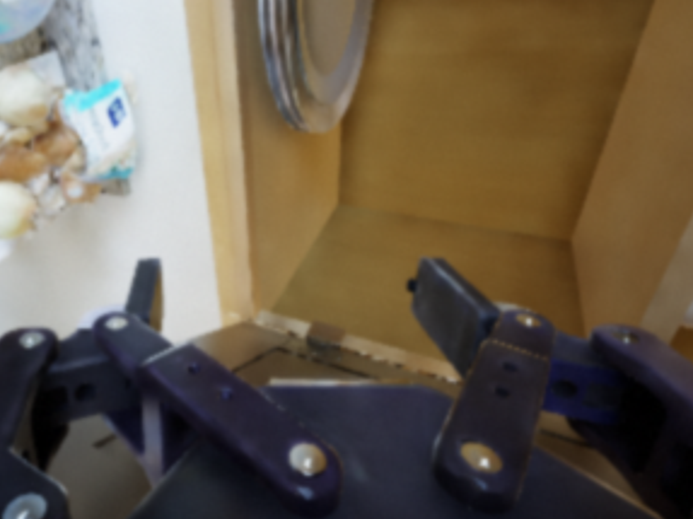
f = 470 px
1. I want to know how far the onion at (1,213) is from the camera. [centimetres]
56.5
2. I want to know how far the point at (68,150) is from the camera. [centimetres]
66.5
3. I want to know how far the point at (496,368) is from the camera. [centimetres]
10.4
